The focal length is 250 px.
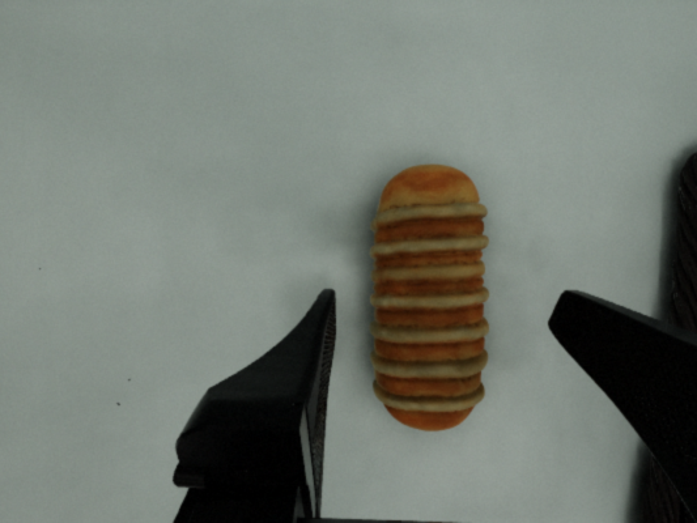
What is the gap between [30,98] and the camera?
6.40 inches

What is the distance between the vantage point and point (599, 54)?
0.159 metres

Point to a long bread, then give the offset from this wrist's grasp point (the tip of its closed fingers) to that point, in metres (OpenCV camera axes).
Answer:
(429,221), offset (-0.003, -0.040, 0.011)

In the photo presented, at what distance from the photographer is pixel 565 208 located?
160 millimetres

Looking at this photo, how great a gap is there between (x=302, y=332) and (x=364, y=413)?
11.9 cm

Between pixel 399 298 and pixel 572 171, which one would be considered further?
pixel 572 171

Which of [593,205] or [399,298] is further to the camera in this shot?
[593,205]

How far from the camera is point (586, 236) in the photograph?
0.523 ft

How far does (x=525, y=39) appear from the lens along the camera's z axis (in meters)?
0.159

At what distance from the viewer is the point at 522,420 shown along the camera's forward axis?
16.0cm

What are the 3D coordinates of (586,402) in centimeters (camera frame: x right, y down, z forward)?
(15.0, 8.9, 16.0)

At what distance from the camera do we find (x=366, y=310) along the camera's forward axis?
16.1 centimetres

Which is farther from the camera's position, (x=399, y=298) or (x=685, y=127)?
(x=685, y=127)

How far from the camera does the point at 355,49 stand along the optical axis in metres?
0.160

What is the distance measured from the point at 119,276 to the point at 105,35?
0.164 m

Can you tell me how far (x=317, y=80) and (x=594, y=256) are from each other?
21.0 cm

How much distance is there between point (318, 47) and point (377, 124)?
0.064 m

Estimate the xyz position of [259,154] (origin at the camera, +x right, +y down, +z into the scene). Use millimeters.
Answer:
(-60, -71, 161)
